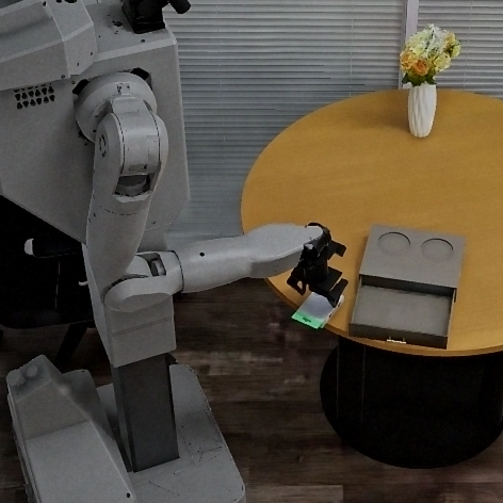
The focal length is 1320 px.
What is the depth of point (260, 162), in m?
3.565
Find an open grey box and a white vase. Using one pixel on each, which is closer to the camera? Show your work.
Open grey box: pixel (402, 258), depth: about 324.4 cm
White vase: pixel (418, 118), depth: about 362.1 cm
Comparison: 324.4 < 362.1
Closer to the camera: open grey box
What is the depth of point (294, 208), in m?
3.437
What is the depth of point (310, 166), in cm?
356.2
